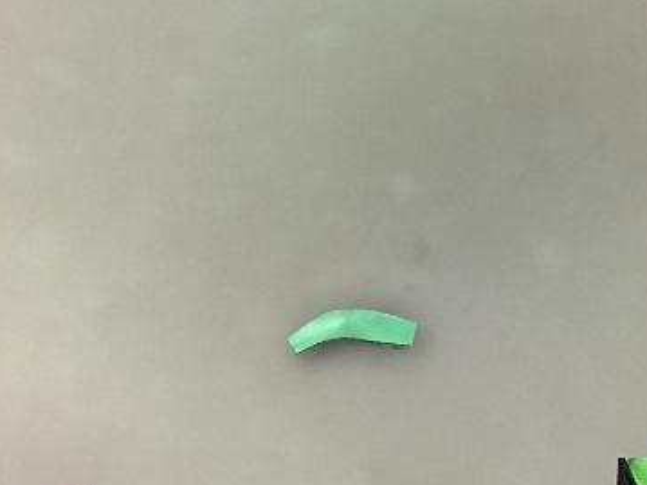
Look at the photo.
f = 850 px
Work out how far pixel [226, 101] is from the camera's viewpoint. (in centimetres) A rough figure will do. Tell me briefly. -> Along the camera's viewing axis, pixel [226, 101] is 30 cm out.
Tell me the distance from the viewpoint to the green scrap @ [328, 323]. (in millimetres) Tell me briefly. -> Measured from the camera, the green scrap @ [328, 323] is 256 mm away.
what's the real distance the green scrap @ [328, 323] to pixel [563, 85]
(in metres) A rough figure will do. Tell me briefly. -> Straight-line distance, the green scrap @ [328, 323] to pixel [563, 85]: 0.12 m.
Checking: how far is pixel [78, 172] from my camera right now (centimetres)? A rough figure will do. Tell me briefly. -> In camera coordinates, pixel [78, 172] has a depth of 29 cm.
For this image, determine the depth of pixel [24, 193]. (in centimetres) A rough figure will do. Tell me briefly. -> In this image, the depth of pixel [24, 193] is roughly 29 cm.
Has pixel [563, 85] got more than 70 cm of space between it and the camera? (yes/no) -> no
